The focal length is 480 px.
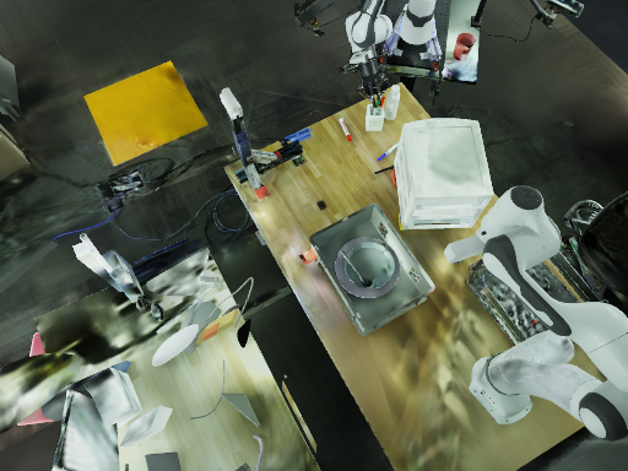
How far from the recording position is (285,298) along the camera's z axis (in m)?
2.577

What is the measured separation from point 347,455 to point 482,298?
1.065m

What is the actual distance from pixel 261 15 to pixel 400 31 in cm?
158.6

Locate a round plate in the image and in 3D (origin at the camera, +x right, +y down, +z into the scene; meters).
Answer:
(367,292), at (0.199, 0.212, 1.792)

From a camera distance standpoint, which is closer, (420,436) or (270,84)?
(420,436)

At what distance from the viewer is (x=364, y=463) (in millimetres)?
2251

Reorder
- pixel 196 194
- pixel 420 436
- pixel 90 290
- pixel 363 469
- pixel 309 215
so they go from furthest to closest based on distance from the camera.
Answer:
pixel 196 194, pixel 90 290, pixel 363 469, pixel 309 215, pixel 420 436

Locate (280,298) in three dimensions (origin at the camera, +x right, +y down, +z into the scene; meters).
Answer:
(-0.181, 0.338, 2.578)

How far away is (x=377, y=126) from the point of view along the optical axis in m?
2.071

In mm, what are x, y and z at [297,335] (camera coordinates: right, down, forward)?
(-86, 518, 2496)

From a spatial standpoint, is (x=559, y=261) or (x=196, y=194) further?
(x=196, y=194)

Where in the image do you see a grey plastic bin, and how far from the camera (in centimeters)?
[396, 298], 178.6 centimeters

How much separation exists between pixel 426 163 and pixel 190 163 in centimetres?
170.4

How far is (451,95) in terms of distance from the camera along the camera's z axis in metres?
3.122

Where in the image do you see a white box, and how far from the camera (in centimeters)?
(377, 125), 206.3 centimeters

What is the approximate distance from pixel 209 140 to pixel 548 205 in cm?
206.7

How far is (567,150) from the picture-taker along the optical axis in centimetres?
294.3

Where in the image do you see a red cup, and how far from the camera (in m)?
[461,52], 2.176 m

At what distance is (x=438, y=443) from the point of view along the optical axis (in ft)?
5.212

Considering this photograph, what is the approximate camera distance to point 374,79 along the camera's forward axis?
6.320ft

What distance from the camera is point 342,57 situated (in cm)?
326.2

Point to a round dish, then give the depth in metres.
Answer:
(371, 260), 1.843 metres
